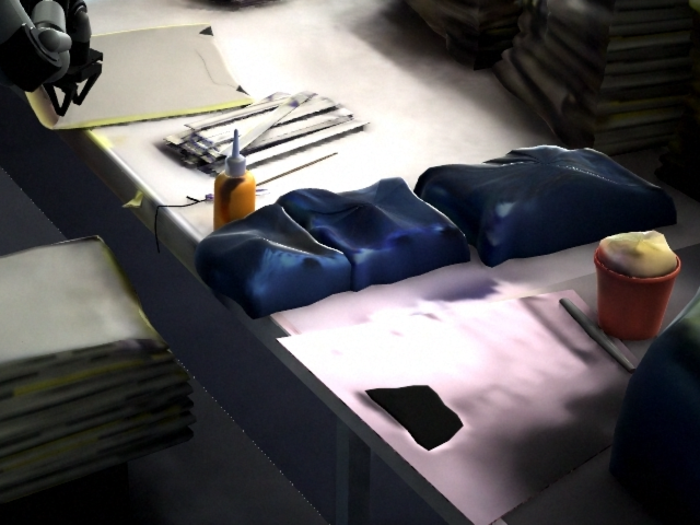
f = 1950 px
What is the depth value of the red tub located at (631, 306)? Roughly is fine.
Around 2.8 meters.
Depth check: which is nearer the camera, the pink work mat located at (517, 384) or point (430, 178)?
I'd say the pink work mat located at (517, 384).
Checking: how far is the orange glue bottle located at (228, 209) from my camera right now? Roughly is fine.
Close to 3.1 meters.
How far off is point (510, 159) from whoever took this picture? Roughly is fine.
Maybe 3.2 meters.
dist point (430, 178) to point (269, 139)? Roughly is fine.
Approximately 0.4 meters.
